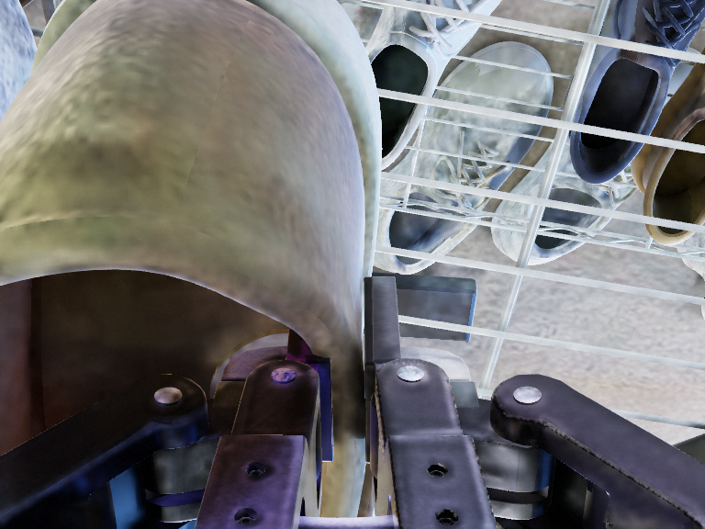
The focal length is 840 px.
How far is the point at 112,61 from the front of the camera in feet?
0.421

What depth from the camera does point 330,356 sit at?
148 mm

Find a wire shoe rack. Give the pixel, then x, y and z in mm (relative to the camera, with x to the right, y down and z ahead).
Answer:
[594, 30], at (78, -75, 269)

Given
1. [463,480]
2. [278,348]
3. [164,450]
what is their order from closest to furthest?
[463,480] < [164,450] < [278,348]

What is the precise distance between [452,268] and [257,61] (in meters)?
0.866

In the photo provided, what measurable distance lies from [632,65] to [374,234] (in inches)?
22.09

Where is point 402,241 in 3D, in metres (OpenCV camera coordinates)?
(0.056, -0.025, 0.942)

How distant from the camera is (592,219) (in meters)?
0.896

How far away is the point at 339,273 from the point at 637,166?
649mm

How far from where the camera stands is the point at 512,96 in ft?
2.689

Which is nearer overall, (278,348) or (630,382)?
(278,348)

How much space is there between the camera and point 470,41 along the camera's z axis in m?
0.853

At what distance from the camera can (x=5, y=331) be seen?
0.179m

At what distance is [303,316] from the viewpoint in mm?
133

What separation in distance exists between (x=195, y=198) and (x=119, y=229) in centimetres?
1.2

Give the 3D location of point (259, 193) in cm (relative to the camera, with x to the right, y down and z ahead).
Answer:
(-1.4, -1.1, 12.4)

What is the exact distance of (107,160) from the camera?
115mm

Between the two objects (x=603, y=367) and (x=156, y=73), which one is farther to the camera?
(x=603, y=367)
